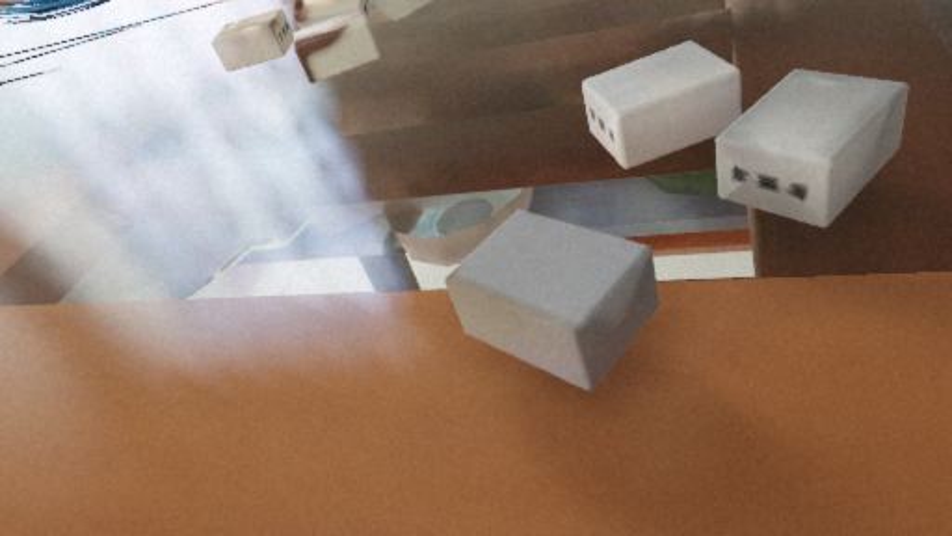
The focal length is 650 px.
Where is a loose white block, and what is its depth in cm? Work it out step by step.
Position in the image: (335, 49)
Edge pixels: (299, 59), (371, 32)
Span in pixels = √((371 - 299)² + (59 - 32)²) = 77 px
Real span ≈ 3.2 cm
Distance from the camera = focal length · real span / span in pixels = 650 · 3.2 / 77 = 27.0 cm
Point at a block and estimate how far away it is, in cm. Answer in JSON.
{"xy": [582, 300], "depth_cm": 11.3}
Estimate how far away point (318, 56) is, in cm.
27.5
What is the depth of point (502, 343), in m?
0.13
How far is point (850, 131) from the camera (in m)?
0.13
